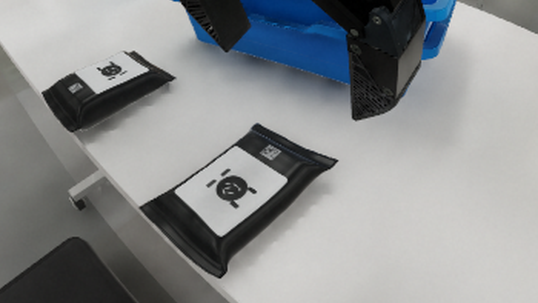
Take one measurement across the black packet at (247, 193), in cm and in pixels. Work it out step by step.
True size ≈ 6.6 cm
Endpoints: (213, 159), (274, 221)
Size in the image = √((274 - 213)² + (221 - 159)²) = 87 px
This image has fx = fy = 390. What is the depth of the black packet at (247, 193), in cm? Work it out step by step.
Distance = focal length × true size / size in the image = 390 × 6.6 / 87 = 29.6 cm
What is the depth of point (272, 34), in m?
0.403
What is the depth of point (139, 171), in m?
0.327
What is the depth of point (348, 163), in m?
0.319
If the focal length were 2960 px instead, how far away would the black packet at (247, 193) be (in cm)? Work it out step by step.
Distance = focal length × true size / size in the image = 2960 × 6.6 / 87 = 224.6 cm
